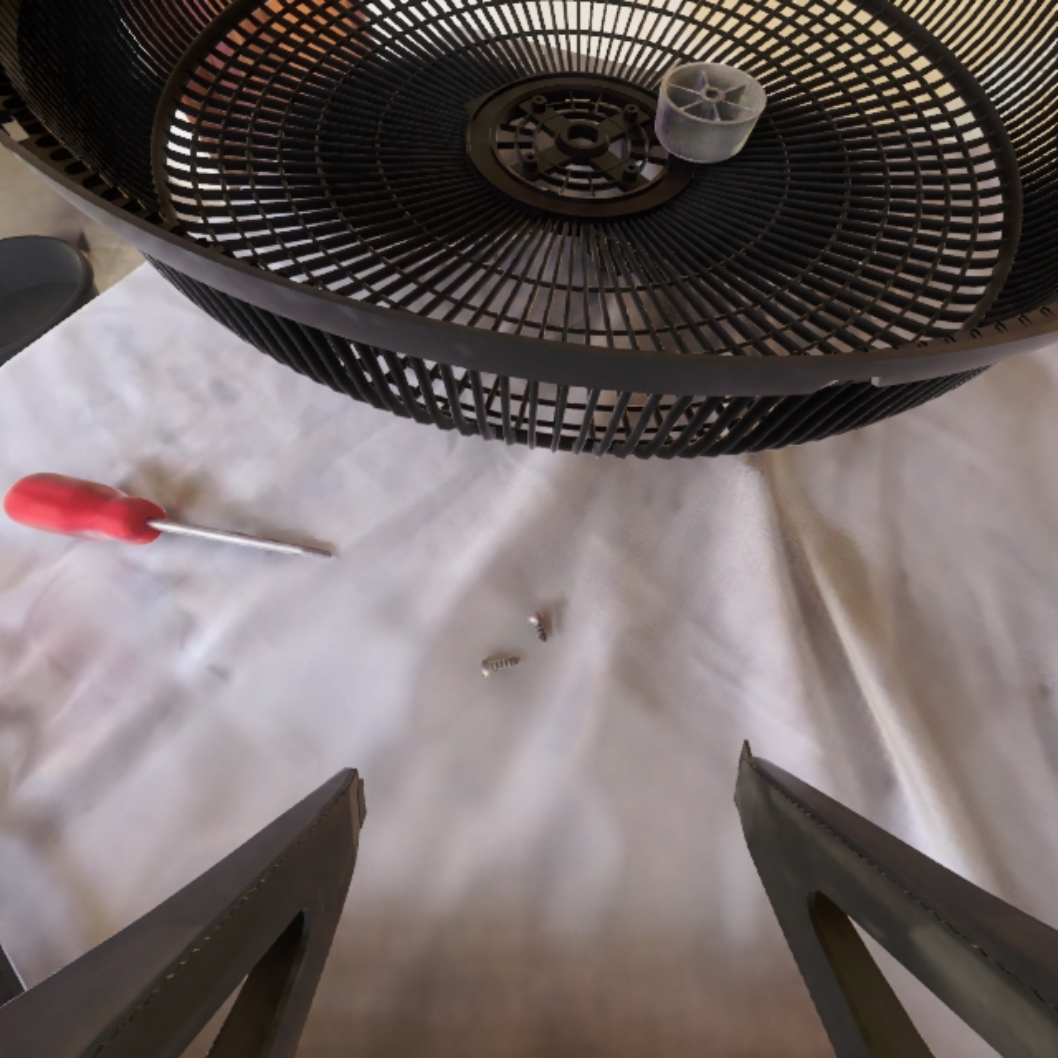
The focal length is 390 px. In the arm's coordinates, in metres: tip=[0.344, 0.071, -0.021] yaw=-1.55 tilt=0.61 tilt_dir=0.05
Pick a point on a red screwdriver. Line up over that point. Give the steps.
Red screwdriver: pixel (42, 493)
Where the gripper would land: (546, 747)
Gap right in the image ≈ -0.181 m
Gap up in the image ≈ 0.082 m
Image right, in the arm's axes = (cos(yaw), sin(yaw)) = (cos(-1.55), sin(-1.55)) = (0.021, -1.000)
Image up, in the arm's axes = (-sin(yaw), cos(yaw)) = (1.000, 0.021)
Move = gap right × image right + gap up × image up = -0.181 × (0.021, -1.000) + 0.082 × (1.000, 0.021) = (0.078, 0.183) m
New position = tip + move = (0.344, 0.071) + (0.078, 0.183) = (0.422, 0.254) m
Distance to move = √(0.078² + 0.183²) = 0.199 m
Lined up before moving (within 0.02 m)? 0.199 ≥ 0.02, so no
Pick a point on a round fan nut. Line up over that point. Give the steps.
Round fan nut: pixel (703, 109)
Where the gripper would land: (546, 747)
Gap right in the image ≈ 0.083 m
Gap up in the image ≈ 0.289 m
Image right, in the arm's axes = (cos(yaw), sin(yaw)) = (cos(-1.55), sin(-1.55)) = (0.021, -1.000)
Image up, in the arm's axes = (-sin(yaw), cos(yaw)) = (1.000, 0.021)
Move = gap right × image right + gap up × image up = 0.083 × (0.021, -1.000) + 0.289 × (1.000, 0.021) = (0.291, -0.077) m
New position = tip + move = (0.344, 0.071) + (0.291, -0.077) = (0.635, -0.006) m
Distance to move = √(0.291² + (-0.077)²) = 0.301 m
Lined up before moving (within 0.02 m)? 0.301 ≥ 0.02, so no
